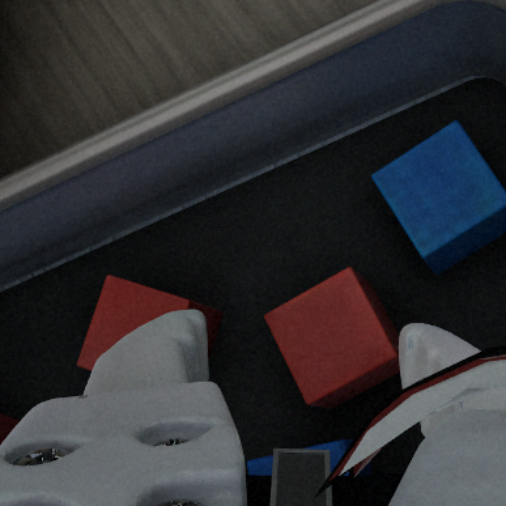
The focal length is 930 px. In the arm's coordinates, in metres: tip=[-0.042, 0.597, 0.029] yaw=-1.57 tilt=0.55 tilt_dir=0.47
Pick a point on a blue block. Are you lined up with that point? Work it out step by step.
Blue block: pixel (443, 191)
Spot straight below the gripper: (330, 355)
Offset right in the picture ≈ 0.022 m
Offset up in the picture ≈ 0.030 m
Picture right, in the arm's axes = (cos(yaw), sin(yaw)) = (cos(-1.57), sin(-1.57)) = (0.001, -1.000)
Picture up, in the arm's axes = (-sin(yaw), cos(yaw)) = (1.000, 0.001)
Move = offset right × picture right + offset up × picture up = 0.022 × (0.001, -1.000) + 0.030 × (1.000, 0.001) = (0.030, -0.022) m
New position = tip + move = (-0.042, 0.597) + (0.030, -0.022) = (-0.012, 0.575) m
Distance to move = √(0.030² + (-0.022)²) = 0.037 m
Lined up (within 0.02 m)? 0.037 ≥ 0.02, so no
